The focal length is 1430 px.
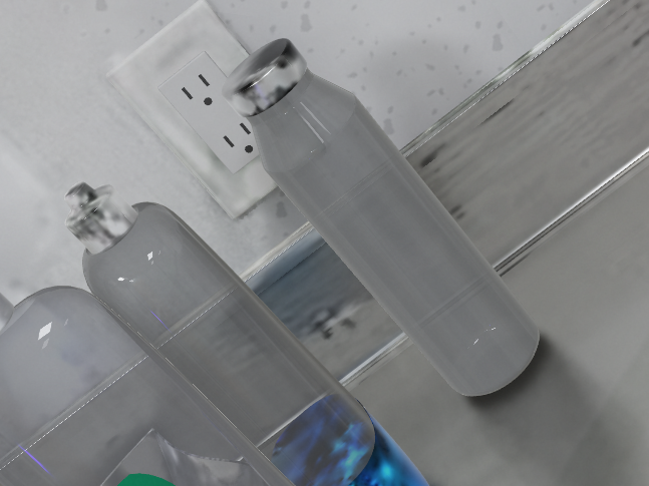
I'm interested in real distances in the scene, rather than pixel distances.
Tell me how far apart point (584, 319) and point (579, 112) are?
0.451ft

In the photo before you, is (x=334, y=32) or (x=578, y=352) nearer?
(x=578, y=352)

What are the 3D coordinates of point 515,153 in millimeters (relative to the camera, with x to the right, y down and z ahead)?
(114, -53, 849)

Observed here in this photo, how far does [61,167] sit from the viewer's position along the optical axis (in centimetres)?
81.8

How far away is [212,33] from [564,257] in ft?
0.796

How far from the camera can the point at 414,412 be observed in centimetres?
81.7

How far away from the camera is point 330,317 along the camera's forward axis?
0.872 metres

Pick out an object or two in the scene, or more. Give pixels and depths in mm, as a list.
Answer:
- bottle (318, 146): 701 mm

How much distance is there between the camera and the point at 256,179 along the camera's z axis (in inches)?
32.78

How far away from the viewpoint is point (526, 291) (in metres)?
0.837

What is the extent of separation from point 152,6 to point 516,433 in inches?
11.99

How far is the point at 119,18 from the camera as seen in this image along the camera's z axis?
790 millimetres

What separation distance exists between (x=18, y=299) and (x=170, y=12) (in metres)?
0.192

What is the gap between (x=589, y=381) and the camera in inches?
28.84

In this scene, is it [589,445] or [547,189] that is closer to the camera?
[589,445]

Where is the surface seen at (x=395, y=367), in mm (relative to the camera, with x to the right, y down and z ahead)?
(43, 76, 869)

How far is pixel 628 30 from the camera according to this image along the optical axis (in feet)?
2.720

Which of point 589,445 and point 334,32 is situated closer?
point 589,445
